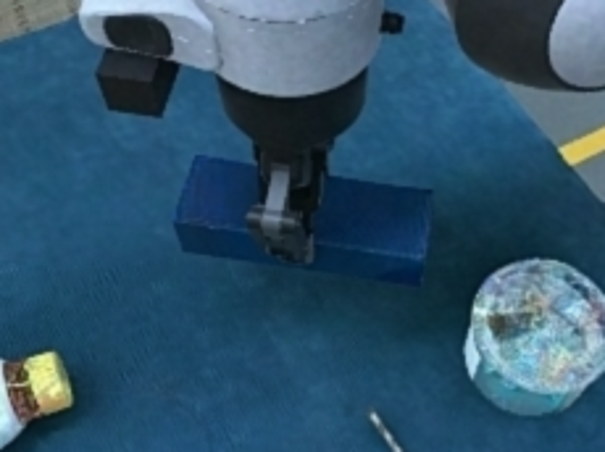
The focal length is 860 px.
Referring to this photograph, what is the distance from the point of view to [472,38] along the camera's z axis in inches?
11.41

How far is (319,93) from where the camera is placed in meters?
0.40

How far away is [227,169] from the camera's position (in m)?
0.56

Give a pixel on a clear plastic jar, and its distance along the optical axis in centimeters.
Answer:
[503,400], 60.0 centimeters

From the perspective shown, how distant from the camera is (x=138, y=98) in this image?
1.347 feet

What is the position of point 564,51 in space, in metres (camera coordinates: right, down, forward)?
(0.085, -0.057, 0.272)

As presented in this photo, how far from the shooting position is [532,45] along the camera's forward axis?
274 millimetres

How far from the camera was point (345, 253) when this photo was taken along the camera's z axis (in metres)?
0.53

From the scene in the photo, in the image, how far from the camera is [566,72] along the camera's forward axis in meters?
0.28

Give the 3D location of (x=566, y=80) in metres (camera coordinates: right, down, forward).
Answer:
(0.091, -0.050, 0.287)

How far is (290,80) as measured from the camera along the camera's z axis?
1.247ft
